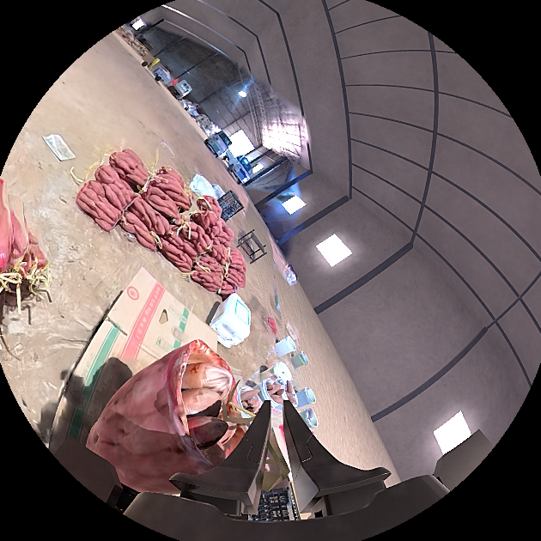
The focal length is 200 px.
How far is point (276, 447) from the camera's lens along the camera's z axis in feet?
0.29

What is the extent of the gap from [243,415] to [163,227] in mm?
1199

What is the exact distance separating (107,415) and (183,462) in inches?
4.79

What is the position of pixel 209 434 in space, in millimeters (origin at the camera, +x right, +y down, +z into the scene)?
(-36, 99, 86)

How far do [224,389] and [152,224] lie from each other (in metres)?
1.26

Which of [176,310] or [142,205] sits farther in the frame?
[142,205]

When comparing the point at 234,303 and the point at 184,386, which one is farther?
the point at 234,303

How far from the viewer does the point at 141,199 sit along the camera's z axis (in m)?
1.00

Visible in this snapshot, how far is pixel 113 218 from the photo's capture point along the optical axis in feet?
2.79

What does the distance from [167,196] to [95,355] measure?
110.6 cm

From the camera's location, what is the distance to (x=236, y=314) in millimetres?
1306

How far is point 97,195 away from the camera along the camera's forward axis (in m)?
0.73

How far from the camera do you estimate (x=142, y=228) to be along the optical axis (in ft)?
3.49

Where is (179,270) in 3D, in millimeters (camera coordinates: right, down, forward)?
(-695, -3, 1404)

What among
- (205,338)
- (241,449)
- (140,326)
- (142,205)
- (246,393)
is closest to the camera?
(241,449)

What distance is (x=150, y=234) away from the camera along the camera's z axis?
1.13 meters

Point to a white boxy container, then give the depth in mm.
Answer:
[237, 330], 1297 mm

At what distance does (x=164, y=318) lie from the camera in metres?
0.60
